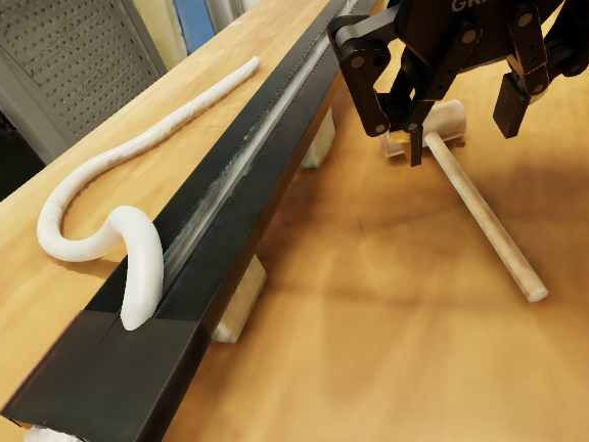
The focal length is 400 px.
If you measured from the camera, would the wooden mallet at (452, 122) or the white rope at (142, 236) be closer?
The white rope.

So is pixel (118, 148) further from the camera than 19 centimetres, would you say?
Yes.

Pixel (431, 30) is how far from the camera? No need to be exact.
17 centimetres.

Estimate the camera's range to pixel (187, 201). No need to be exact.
25 centimetres.

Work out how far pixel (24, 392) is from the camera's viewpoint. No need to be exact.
17 centimetres.

